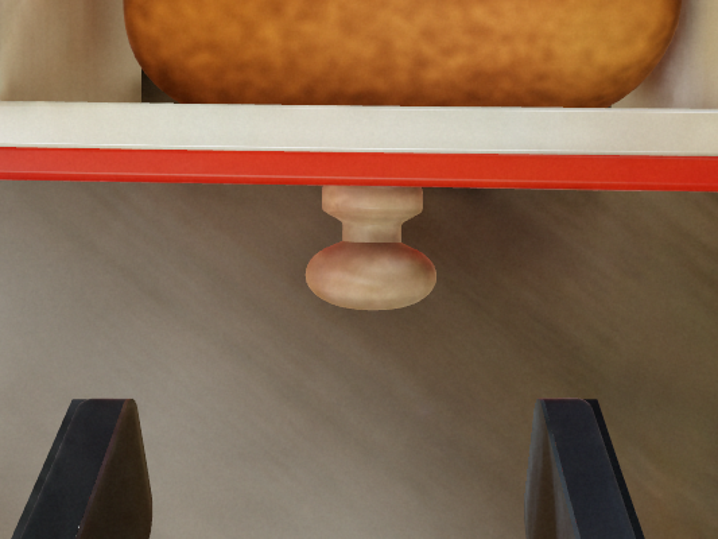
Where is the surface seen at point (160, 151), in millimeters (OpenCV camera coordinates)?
(-26, -16, 129)

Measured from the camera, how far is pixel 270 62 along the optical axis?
163 millimetres

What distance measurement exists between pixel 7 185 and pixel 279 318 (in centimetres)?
7.1

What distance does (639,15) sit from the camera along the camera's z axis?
153 millimetres

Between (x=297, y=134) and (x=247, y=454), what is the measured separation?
11.9 cm

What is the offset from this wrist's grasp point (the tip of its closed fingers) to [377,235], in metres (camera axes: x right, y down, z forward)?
(0.006, -0.029, 0.039)

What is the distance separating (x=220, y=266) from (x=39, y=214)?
4.4 centimetres

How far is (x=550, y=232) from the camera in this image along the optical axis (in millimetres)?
225

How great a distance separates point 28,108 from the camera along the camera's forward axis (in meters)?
0.129

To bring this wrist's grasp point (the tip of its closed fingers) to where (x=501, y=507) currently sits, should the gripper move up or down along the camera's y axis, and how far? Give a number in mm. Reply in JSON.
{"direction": "down", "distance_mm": 33}

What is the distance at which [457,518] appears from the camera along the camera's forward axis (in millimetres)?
228

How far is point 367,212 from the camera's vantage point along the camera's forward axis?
164 mm

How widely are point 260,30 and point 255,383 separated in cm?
9.5

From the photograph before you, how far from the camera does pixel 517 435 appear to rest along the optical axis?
227 millimetres

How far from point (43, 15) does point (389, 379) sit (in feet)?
0.378

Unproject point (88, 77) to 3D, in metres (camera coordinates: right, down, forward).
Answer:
(-0.048, -0.034, 0.173)

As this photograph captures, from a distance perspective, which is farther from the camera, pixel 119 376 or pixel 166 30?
pixel 119 376

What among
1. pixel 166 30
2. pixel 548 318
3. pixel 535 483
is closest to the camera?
pixel 535 483

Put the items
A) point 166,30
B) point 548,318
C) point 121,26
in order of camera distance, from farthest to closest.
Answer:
point 548,318 → point 121,26 → point 166,30

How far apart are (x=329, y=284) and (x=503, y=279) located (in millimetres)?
72

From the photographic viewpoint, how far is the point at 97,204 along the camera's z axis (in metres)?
0.227

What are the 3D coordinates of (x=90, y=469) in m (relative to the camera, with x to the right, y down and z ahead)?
(-0.030, 0.022, 0.108)

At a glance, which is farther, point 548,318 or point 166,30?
point 548,318

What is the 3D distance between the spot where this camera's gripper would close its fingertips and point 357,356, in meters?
0.099

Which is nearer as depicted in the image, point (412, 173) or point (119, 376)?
point (412, 173)

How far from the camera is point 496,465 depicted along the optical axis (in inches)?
8.96

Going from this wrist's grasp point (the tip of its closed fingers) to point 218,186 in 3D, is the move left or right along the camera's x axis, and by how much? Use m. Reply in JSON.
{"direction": "left", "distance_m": 0.030}
